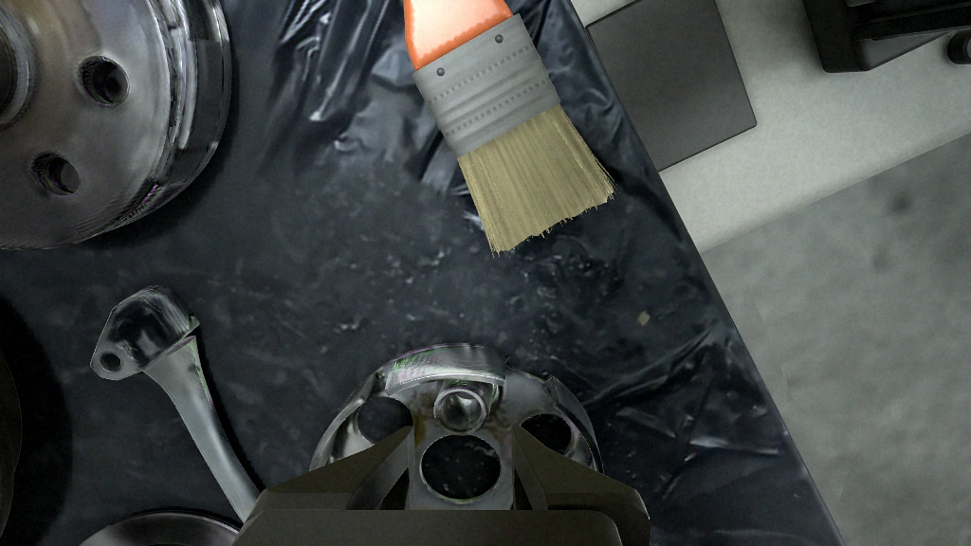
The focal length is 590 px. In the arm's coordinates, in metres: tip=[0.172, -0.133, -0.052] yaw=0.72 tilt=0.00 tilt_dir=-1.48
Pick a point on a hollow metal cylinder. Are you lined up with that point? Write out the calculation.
Hollow metal cylinder: at (448, 407)
Spot straight below the gripper: (466, 393)
Gap right in the image ≈ -0.007 m
Gap up in the image ≈ 0.001 m
Image right, in the arm's axes = (cos(yaw), sin(yaw)) = (cos(0.72), sin(0.72)) = (0.752, 0.659)
Image up, in the arm's axes = (-sin(yaw), cos(yaw)) = (-0.659, 0.752)
Move = gap right * image right + gap up * image up = -0.007 * (0.752, 0.659) + 0.001 * (-0.659, 0.752) = (-0.006, -0.004) m
Target = tip + move = (0.172, -0.133) + (-0.006, -0.004) = (0.166, -0.137) m
Length of the move = sqrt((-0.006)^2 + (-0.004)^2) = 0.007 m
Lined up (within 0.02 m)? 0.007 < 0.02, so yes
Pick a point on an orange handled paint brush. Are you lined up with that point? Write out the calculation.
Orange handled paint brush: at (544, 182)
Spot straight below the gripper: (466, 393)
Gap right in the image ≈ 0.026 m
Gap up in the image ≈ 0.081 m
Image right, in the arm's axes = (cos(yaw), sin(yaw)) = (cos(0.72), sin(0.72)) = (0.752, 0.659)
Image up, in the arm's axes = (-sin(yaw), cos(yaw)) = (-0.659, 0.752)
Move = gap right * image right + gap up * image up = 0.026 * (0.752, 0.659) + 0.081 * (-0.659, 0.752) = (-0.034, 0.078) m
Target = tip + move = (0.172, -0.133) + (-0.034, 0.078) = (0.138, -0.055) m
Length of the move = sqrt((-0.034)^2 + 0.078^2) = 0.085 m
Lined up (within 0.02 m)? 0.085 >= 0.02, so no
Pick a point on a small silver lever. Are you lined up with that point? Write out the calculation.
Small silver lever: at (125, 336)
Spot straight below the gripper: (466, 393)
Gap right in the image ≈ -0.119 m
Gap up in the image ≈ 0.028 m
Image right, in the arm's axes = (cos(yaw), sin(yaw)) = (cos(0.72), sin(0.72)) = (0.752, 0.659)
Image up, in the arm's axes = (-sin(yaw), cos(yaw)) = (-0.659, 0.752)
Move = gap right * image right + gap up * image up = -0.119 * (0.752, 0.659) + 0.028 * (-0.659, 0.752) = (-0.108, -0.057) m
Target = tip + move = (0.172, -0.133) + (-0.108, -0.057) = (0.064, -0.190) m
Length of the move = sqrt((-0.108)^2 + (-0.057)^2) = 0.122 m
Lined up (within 0.02 m)? 0.122 >= 0.02, so no
